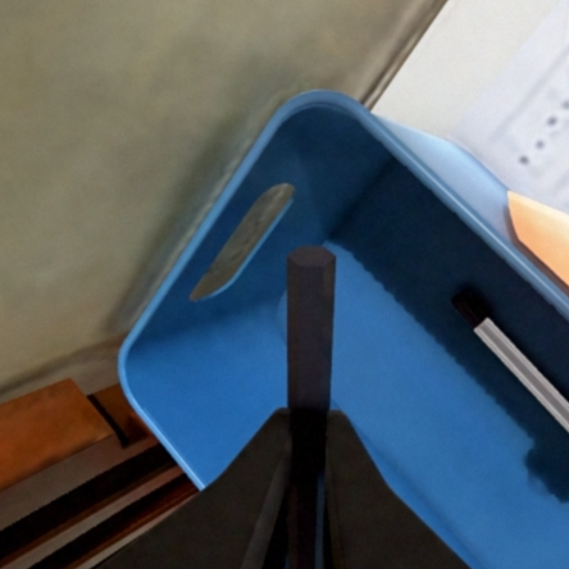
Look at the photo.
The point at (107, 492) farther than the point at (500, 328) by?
0.059 m
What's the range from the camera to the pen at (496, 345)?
0.255 m
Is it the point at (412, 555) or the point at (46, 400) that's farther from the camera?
The point at (46, 400)
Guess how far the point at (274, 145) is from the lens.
0.202 m
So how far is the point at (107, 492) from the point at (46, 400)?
0.098 m
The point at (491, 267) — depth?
0.257 m
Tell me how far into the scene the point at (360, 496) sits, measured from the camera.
0.078 m
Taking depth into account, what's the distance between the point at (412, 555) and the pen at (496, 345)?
0.206 m
